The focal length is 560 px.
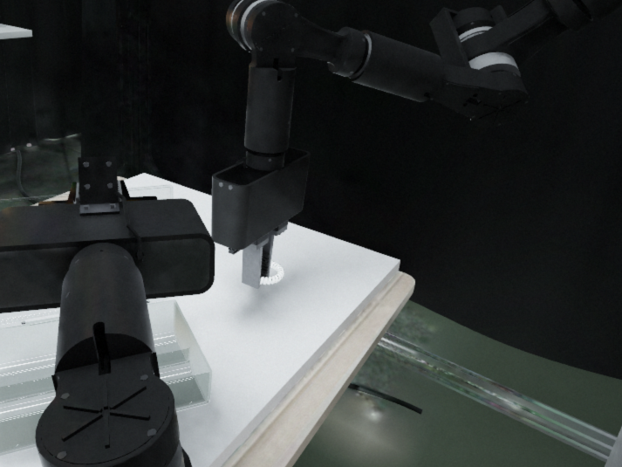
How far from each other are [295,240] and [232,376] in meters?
0.314

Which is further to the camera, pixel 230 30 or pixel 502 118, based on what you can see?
pixel 502 118

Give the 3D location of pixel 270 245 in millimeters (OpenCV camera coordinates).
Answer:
(-48, 14, 665)

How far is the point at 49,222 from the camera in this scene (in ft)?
1.200

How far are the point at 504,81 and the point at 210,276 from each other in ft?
1.657

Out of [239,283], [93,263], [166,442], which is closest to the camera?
[166,442]

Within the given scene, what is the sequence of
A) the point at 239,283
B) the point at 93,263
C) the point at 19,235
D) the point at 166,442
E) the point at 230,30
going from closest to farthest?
the point at 166,442 < the point at 93,263 < the point at 19,235 < the point at 230,30 < the point at 239,283

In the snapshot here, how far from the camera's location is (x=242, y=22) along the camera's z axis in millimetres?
561

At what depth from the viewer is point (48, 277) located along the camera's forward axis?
1.128ft

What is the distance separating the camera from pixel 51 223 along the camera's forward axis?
36.3 cm

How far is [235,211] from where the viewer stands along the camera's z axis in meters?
0.565

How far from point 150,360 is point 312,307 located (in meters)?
0.441

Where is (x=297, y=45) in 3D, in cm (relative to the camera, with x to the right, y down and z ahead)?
(-1.4, -19.0, 55.9)

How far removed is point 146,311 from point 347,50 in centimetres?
41.8

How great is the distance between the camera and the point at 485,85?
704 mm

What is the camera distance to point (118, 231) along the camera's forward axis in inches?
14.19

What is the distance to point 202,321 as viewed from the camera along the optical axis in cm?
64.6

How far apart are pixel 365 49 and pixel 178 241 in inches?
14.48

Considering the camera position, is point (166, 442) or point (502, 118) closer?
point (166, 442)

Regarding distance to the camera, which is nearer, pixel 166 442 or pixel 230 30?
pixel 166 442

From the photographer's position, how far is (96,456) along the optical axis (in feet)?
0.691

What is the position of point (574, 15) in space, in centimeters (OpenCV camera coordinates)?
(30.9, -25.8, 68.0)

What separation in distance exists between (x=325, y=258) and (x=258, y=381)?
0.906 ft
